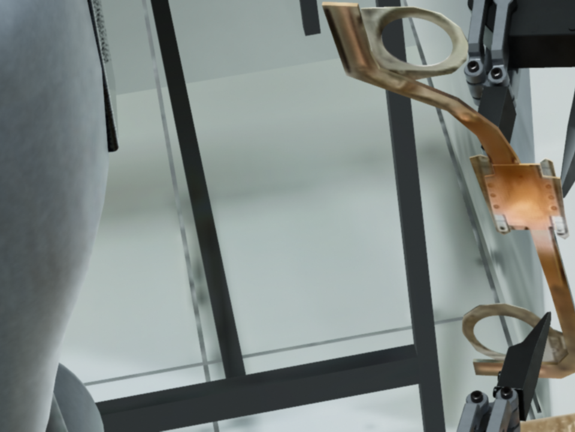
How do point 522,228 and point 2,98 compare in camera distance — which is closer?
point 2,98

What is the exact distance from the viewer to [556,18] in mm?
1385

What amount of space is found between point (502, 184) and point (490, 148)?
0.03 meters

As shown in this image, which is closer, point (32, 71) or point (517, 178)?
point (32, 71)

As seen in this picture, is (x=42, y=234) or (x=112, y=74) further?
(x=112, y=74)

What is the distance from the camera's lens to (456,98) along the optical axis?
4.237 feet

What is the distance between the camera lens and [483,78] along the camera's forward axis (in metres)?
1.38

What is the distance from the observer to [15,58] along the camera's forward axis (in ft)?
4.03

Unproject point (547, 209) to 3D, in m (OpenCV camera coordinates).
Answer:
(0.122, -0.003, 1.338)

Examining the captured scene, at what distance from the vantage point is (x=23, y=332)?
134.1 cm

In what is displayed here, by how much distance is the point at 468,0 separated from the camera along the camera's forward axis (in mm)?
1409

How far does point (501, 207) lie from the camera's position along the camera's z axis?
1.34 m

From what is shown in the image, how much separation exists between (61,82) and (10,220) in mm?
65

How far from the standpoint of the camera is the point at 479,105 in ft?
4.48

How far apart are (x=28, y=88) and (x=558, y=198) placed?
0.26m

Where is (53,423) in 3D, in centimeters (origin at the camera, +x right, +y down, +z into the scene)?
(-12.3, 10.9, 150.8)

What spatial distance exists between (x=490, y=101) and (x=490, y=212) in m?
0.06
